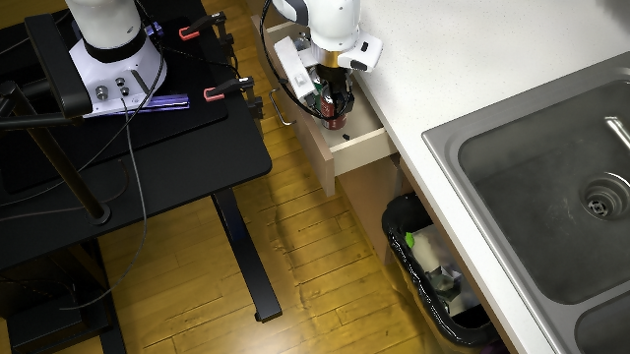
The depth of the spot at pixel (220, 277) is 2.0 m.
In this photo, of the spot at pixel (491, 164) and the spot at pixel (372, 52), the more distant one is the spot at pixel (491, 164).
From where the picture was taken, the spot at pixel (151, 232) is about 2.1 m away.
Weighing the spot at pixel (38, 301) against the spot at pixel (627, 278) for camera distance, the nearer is the spot at pixel (627, 278).
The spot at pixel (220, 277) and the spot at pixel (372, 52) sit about 1.1 m from each other.
